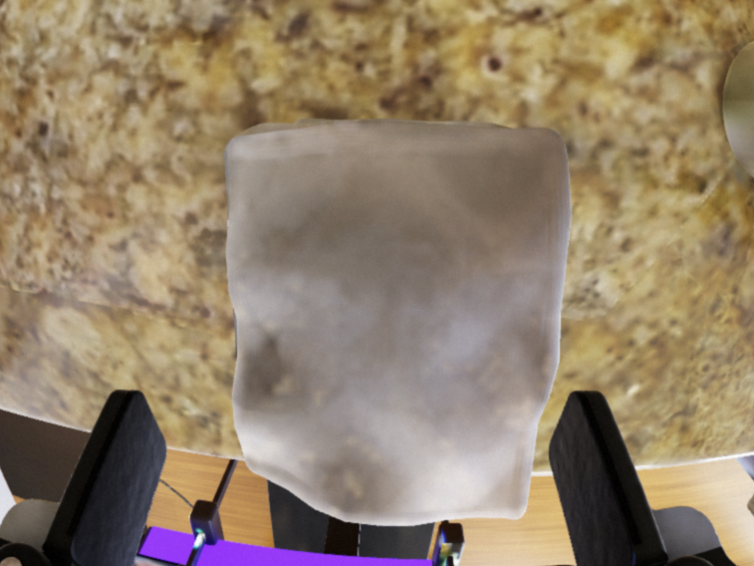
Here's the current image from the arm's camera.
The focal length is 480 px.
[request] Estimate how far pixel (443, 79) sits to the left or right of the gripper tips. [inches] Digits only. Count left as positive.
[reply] -1.3
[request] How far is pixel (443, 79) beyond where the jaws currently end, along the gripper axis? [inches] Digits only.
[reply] 5.0
